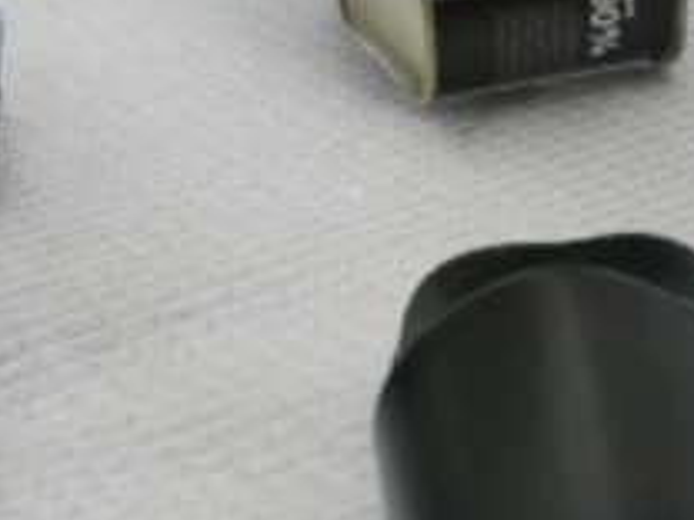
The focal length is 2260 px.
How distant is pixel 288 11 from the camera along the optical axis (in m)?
0.818

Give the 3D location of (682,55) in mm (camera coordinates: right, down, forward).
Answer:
(115, -70, 773)

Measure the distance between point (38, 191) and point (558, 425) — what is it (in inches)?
11.80

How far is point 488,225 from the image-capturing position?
2.187ft

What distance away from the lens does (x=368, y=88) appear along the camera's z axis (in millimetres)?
756

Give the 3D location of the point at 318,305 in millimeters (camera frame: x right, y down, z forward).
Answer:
(-8, 12, 627)

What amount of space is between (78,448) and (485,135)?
8.25 inches

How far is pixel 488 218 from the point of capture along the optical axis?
67.0cm

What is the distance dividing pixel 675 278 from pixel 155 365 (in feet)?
0.455

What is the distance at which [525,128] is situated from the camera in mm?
725

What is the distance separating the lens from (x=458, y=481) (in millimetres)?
435

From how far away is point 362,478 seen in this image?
21.72 inches

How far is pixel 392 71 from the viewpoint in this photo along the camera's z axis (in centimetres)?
76.2

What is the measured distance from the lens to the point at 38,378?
597 millimetres

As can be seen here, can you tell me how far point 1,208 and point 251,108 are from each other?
0.101 m

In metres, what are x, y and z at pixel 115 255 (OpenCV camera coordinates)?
(-0.067, -0.001, 0.656)
